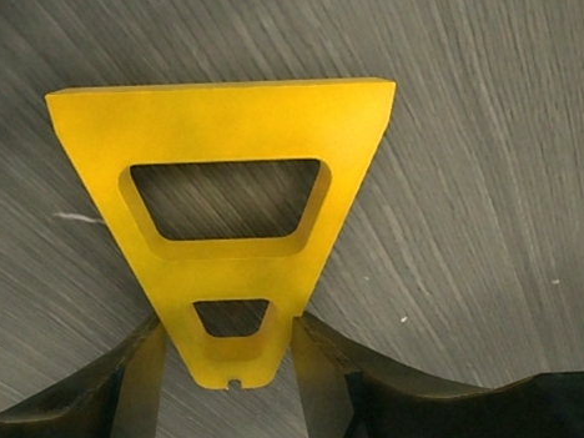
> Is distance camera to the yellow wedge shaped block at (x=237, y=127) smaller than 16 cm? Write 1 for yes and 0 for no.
1
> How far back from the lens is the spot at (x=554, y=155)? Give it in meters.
about 0.158 m
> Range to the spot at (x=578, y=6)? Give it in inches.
about 5.3 in
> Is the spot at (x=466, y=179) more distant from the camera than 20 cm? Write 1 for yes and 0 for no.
0
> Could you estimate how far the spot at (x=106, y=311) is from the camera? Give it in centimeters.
about 14.9 cm
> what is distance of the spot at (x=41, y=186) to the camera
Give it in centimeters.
about 12.1 cm
